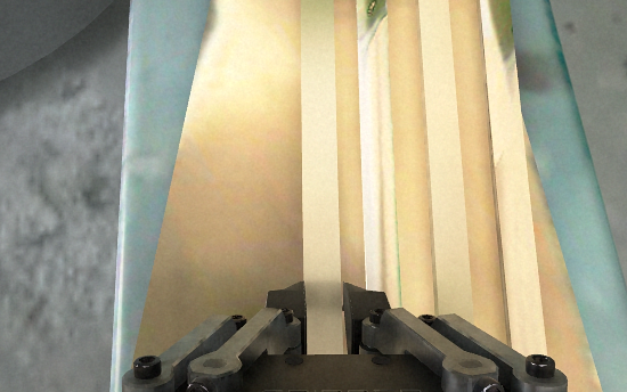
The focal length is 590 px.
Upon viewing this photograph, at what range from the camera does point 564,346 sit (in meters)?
0.25

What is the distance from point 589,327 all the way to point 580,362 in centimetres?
1.6

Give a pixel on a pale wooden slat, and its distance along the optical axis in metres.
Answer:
(316, 6), 0.256 metres

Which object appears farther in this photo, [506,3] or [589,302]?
[506,3]

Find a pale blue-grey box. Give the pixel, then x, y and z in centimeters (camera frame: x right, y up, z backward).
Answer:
(607,323), at (12.7, -5.5, -25.7)

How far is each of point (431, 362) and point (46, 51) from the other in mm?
348

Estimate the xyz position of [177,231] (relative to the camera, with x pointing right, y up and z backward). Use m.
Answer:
(-0.061, -0.016, -0.260)

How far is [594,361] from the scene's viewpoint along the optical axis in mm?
253

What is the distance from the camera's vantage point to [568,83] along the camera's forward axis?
0.28 m

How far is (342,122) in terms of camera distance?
27.5 cm

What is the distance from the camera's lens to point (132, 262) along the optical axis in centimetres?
25.9

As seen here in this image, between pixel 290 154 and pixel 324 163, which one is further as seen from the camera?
pixel 290 154

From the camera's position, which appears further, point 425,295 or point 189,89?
point 189,89

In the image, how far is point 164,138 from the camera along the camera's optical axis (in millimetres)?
273

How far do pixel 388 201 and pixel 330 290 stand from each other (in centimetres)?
5.4

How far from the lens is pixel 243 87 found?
27.8cm

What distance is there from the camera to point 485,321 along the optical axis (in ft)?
0.83

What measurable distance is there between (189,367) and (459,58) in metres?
0.22

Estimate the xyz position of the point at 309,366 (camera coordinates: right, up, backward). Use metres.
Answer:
(-0.001, -0.039, -0.134)
